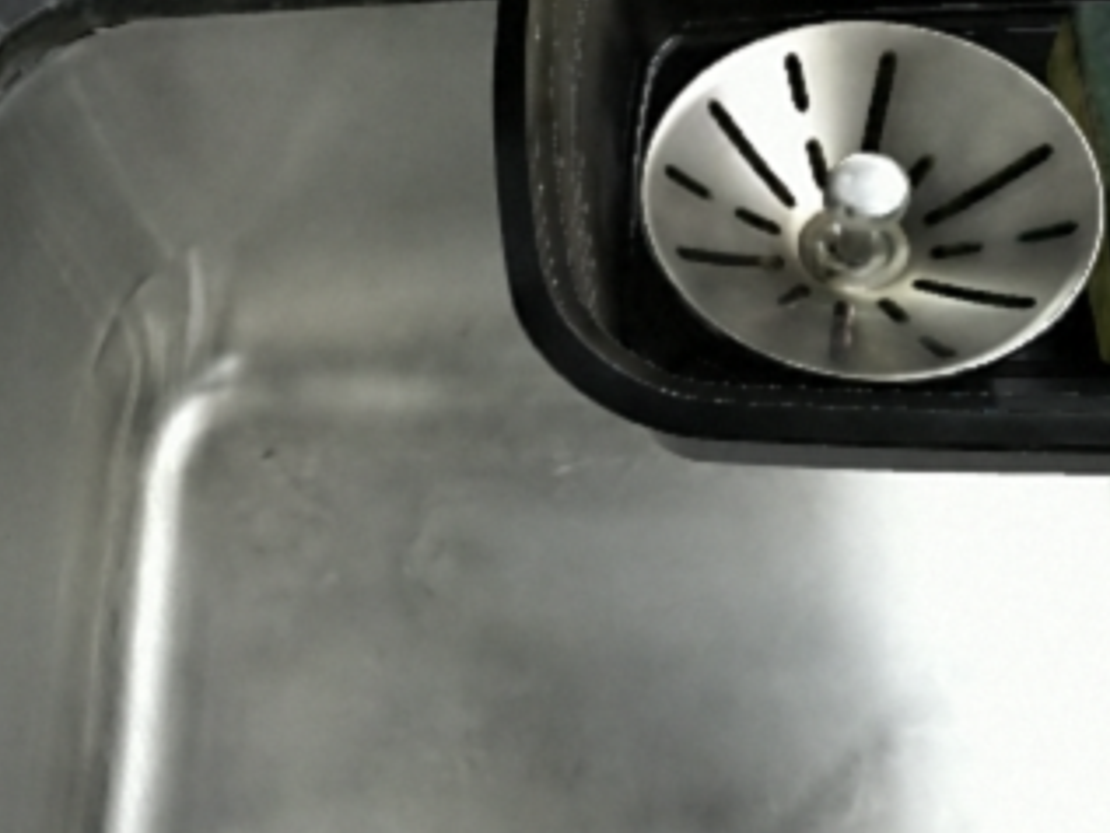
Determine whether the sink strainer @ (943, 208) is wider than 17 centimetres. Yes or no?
No

